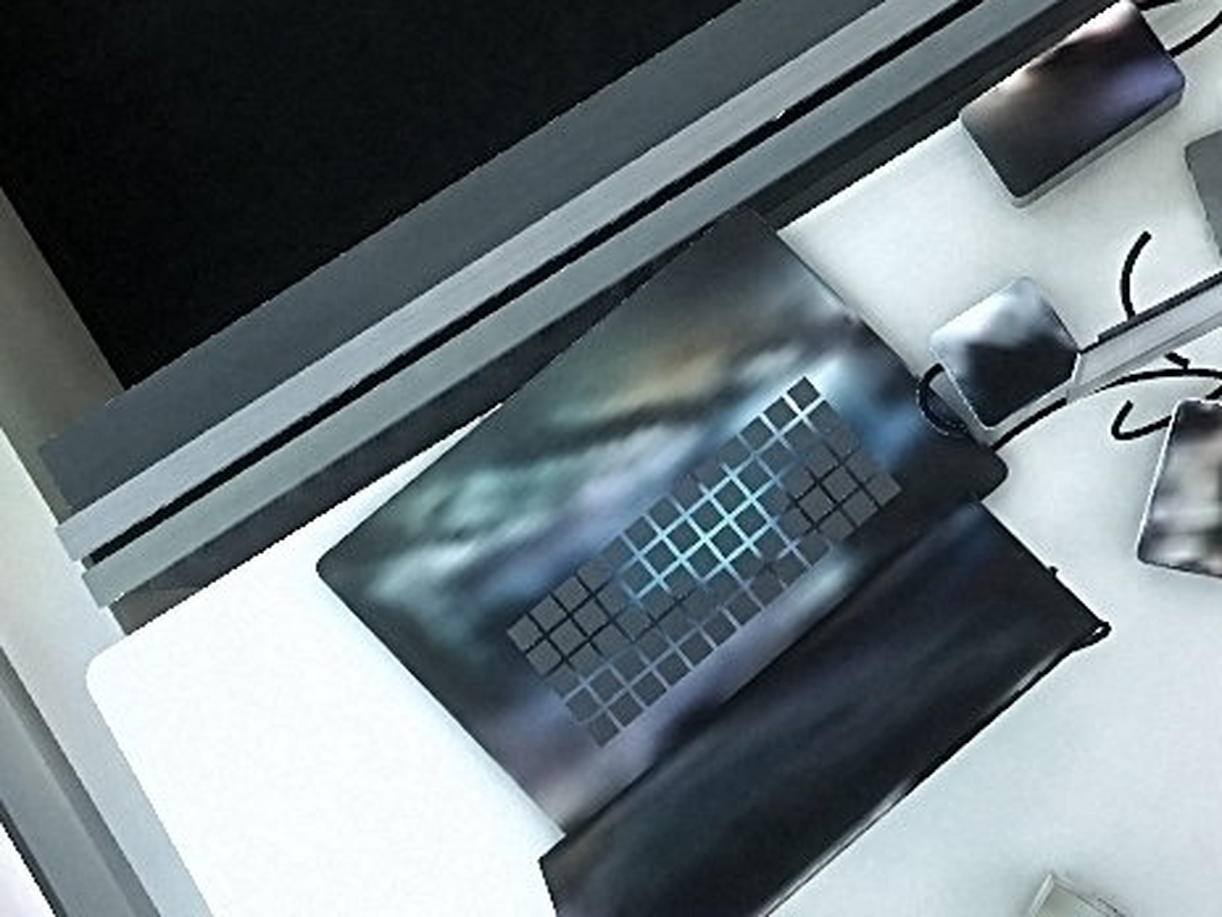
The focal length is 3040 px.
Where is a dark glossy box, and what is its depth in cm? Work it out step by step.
Location: (1117, 88)
Opposite edges: (982, 164), (1161, 44)
Size in the image = sqrt((1161 - 982)^2 + (164 - 44)^2) = 216 px
Real size: about 13.1 cm
Distance = focal length * real size / size in the image = 3040 * 13.1 / 216 = 184.4 cm
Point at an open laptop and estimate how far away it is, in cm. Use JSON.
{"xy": [707, 451], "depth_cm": 189.6}
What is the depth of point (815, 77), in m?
2.08
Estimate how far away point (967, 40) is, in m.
2.07
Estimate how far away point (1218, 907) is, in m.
1.85
